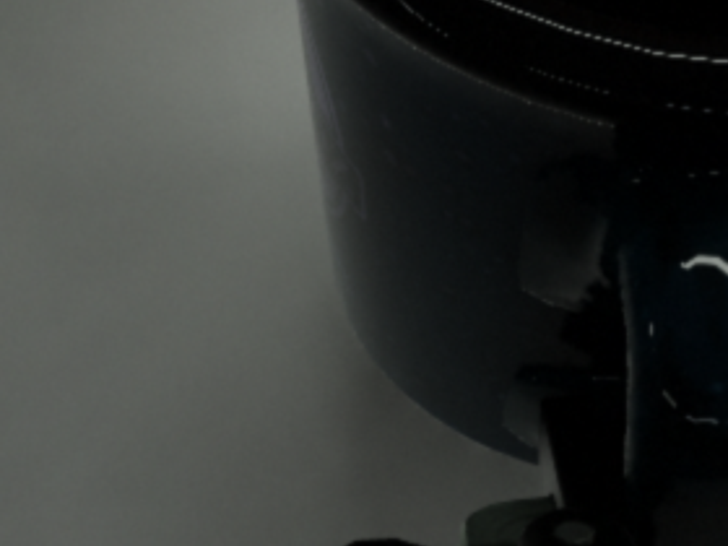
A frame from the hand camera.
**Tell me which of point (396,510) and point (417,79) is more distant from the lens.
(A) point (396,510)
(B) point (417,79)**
A

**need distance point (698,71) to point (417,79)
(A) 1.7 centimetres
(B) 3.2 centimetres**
B

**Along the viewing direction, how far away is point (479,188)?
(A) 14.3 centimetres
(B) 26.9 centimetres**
A

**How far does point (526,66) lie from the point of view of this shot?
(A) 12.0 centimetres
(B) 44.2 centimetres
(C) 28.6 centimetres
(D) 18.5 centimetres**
A

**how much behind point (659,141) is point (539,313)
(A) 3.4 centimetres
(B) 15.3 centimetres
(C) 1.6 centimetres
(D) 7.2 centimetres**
A

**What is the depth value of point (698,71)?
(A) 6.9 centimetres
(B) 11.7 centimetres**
B

